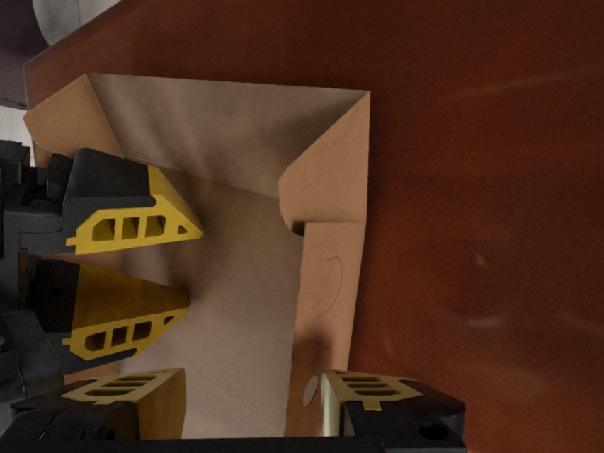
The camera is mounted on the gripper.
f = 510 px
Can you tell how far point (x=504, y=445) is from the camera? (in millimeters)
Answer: 165 mm
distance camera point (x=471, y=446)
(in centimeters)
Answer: 17.3 cm
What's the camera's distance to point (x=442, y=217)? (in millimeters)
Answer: 170 mm
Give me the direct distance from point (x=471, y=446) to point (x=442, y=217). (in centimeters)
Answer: 7.8 cm
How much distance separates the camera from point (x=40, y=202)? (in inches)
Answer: 7.7 in
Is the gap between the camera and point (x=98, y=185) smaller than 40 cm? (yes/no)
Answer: yes
